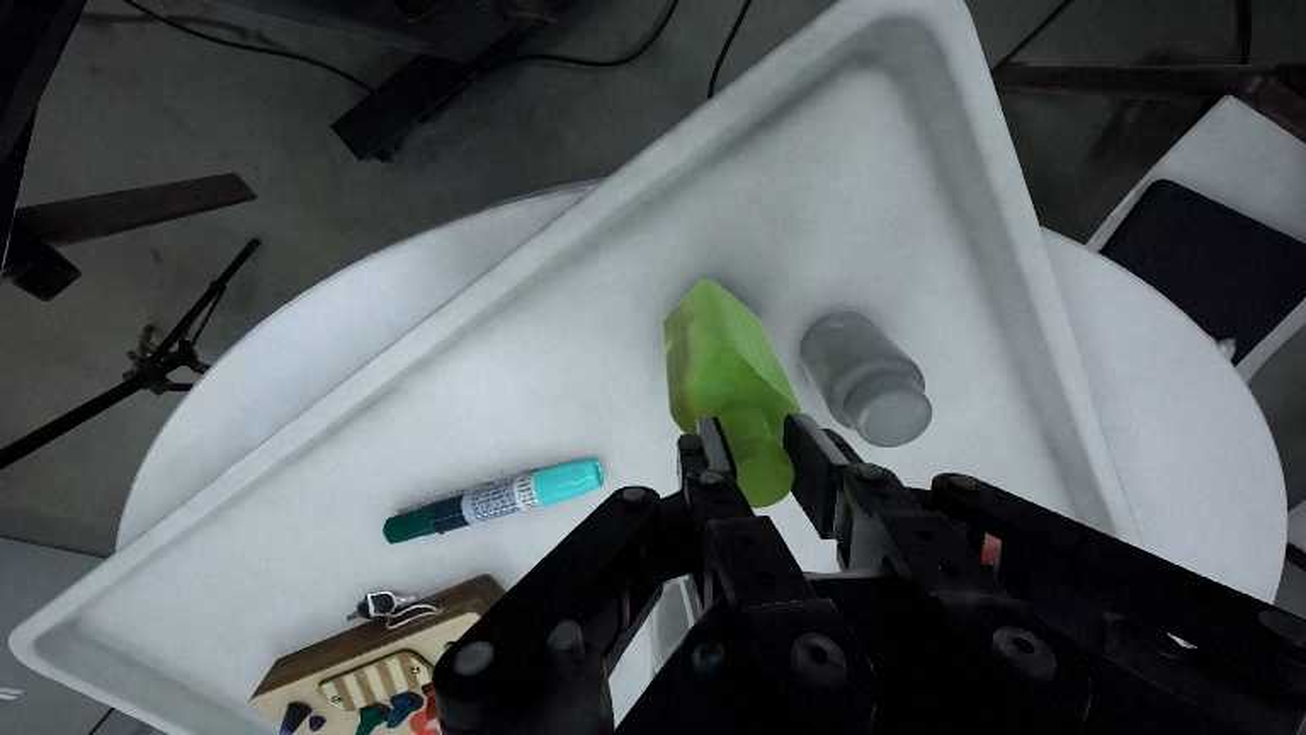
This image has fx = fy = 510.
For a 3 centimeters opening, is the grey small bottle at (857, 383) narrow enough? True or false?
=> false
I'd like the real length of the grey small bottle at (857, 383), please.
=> 7.6 centimeters
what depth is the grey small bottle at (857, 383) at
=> 22.2 centimeters
